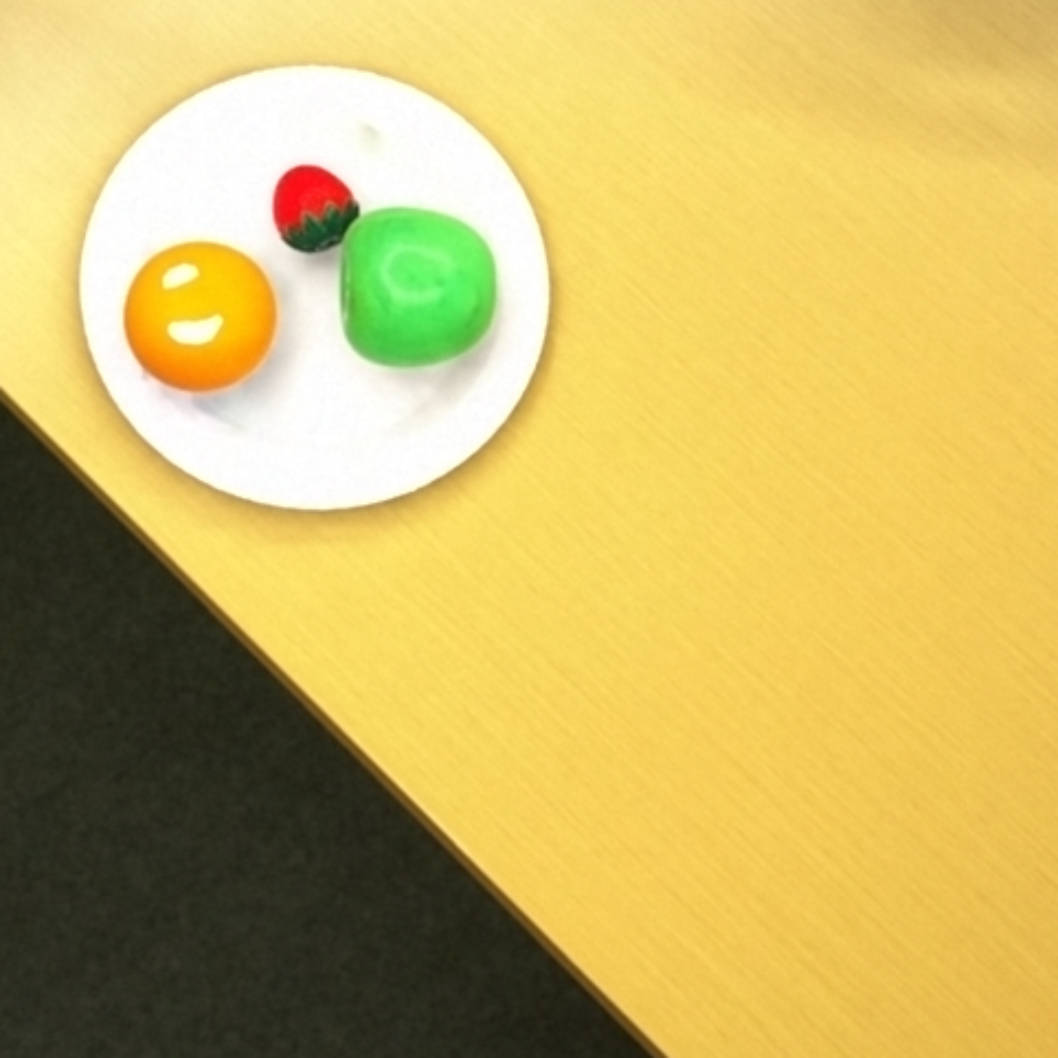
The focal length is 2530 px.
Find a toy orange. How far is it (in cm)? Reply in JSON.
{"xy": [220, 319], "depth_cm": 118.0}
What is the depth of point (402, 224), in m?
1.180
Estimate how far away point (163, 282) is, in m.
1.189
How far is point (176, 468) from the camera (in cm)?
121.9
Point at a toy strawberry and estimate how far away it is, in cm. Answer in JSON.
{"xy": [323, 196], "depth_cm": 122.1}
